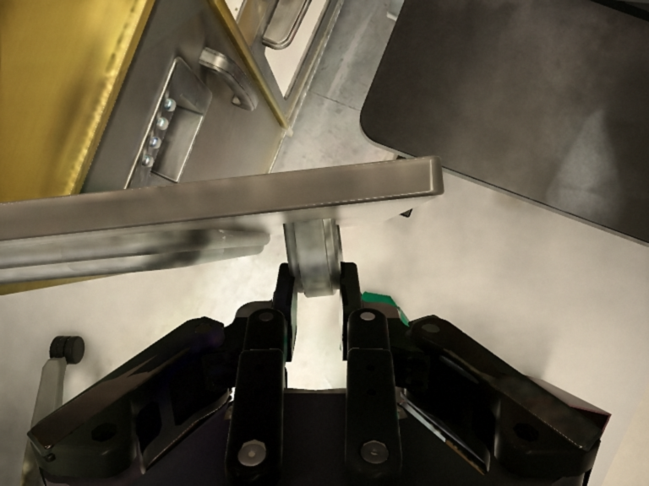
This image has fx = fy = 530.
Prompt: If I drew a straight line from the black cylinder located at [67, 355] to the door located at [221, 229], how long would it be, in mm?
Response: 1042 mm

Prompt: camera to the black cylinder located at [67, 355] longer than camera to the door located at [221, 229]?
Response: yep

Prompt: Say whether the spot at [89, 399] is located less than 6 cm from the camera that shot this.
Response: nope

